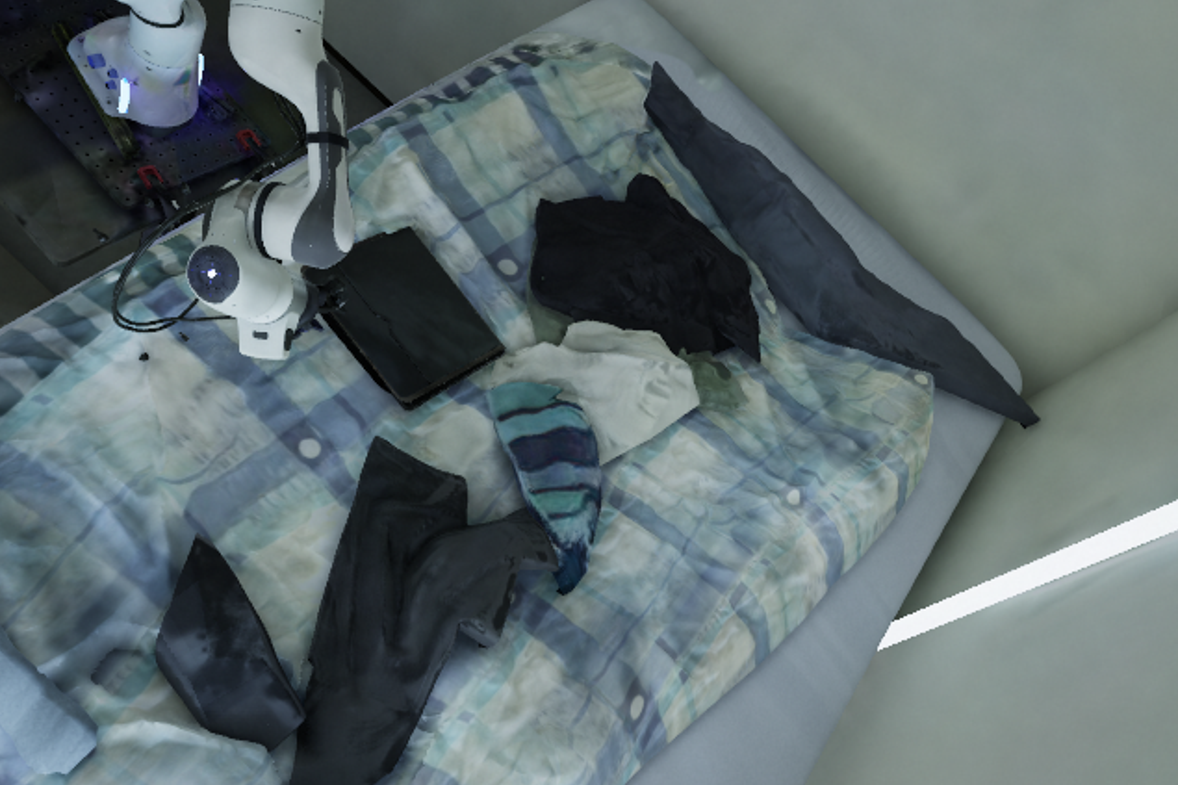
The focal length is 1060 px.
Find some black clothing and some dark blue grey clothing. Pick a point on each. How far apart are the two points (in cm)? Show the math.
Black clothing: pixel (583, 253), depth ≈ 194.6 cm
Dark blue grey clothing: pixel (815, 262), depth ≈ 223.7 cm
Difference across the image ≈ 45.5 cm
Depth difference = 223.7 − 194.6 = 29.1 cm
Distance = √(difference across the image² + depth difference²) = √(45.5² + 29.1²) = 54.0 cm
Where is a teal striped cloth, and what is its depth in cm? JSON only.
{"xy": [531, 440], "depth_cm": 174.4}
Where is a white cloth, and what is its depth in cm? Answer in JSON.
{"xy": [644, 396], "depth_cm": 184.4}
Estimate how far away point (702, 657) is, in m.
1.686
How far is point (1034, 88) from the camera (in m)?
2.199
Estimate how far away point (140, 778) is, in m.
1.220
